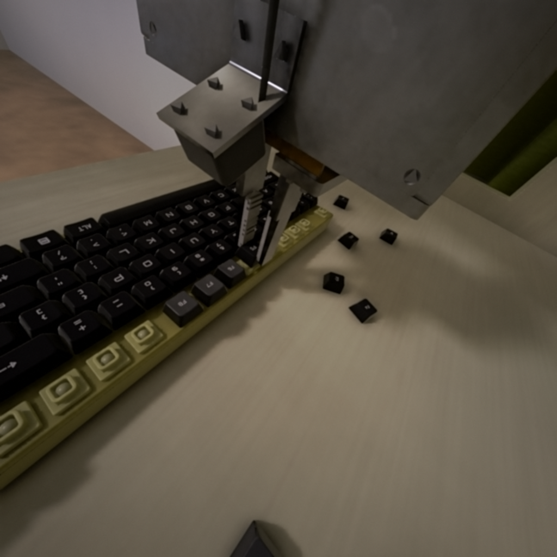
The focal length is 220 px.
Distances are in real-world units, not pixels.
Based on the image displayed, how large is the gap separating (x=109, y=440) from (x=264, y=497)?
0.082 metres

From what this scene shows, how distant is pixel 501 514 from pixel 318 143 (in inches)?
9.08

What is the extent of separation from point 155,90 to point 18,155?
2.785 ft

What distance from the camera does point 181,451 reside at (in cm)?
11.5

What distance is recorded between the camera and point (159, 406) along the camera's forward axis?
0.408 ft

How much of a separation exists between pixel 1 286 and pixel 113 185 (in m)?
0.140

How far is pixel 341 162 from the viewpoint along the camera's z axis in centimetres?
7.8

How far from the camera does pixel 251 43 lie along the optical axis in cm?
7.4

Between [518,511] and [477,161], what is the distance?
66.1 centimetres

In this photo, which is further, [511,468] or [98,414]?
[511,468]

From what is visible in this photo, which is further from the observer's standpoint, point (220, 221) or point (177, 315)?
point (220, 221)

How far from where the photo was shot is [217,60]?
0.086m

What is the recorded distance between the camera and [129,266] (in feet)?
0.497

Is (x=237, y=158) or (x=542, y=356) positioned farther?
(x=542, y=356)

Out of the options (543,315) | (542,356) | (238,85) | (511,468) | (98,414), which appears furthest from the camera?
(543,315)

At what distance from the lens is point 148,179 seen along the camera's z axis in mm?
241

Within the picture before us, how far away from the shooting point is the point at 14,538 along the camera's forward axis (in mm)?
88

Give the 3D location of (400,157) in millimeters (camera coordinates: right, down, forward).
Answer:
(36, -36, 67)

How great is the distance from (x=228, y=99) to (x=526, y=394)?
30.5 centimetres

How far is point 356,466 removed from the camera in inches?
5.14

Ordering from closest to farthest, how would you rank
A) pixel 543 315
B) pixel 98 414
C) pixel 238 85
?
1. pixel 238 85
2. pixel 98 414
3. pixel 543 315

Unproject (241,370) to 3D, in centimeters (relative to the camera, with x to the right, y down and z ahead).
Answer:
(-2.4, 6.0, 14.7)

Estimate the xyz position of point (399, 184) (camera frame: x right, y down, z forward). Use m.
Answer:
(0.038, -0.030, 0.071)
